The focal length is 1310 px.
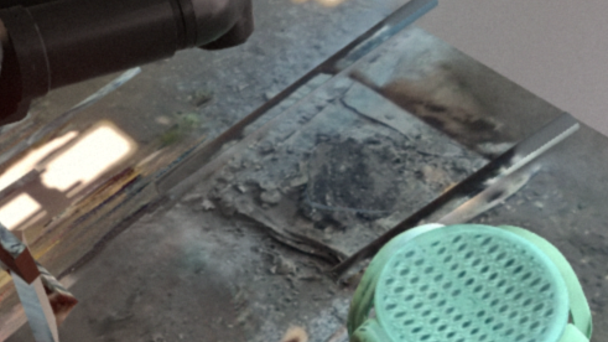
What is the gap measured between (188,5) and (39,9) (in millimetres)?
150

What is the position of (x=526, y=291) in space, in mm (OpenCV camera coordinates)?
(313, 170, 1840)

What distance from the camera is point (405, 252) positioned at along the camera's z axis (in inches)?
74.38

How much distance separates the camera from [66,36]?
1.282 metres

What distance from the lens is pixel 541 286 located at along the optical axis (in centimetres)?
183.8

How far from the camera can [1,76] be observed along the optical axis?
131.6 cm

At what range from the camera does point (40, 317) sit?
181.6cm

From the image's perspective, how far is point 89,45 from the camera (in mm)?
1293

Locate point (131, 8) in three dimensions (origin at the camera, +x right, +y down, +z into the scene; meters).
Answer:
(-0.171, -0.162, 1.312)

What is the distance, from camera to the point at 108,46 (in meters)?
1.302

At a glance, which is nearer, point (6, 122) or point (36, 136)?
point (6, 122)

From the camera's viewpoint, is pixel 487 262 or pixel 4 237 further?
pixel 487 262

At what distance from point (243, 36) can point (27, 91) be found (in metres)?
0.255

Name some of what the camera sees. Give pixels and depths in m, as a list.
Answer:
- grey rod (29, 139): 1.736 m
- green plastic seat (420, 295): 1.849 m

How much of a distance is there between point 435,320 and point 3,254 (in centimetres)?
59.1

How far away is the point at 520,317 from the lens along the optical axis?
1.812m

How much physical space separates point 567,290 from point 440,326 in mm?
196

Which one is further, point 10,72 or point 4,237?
point 4,237
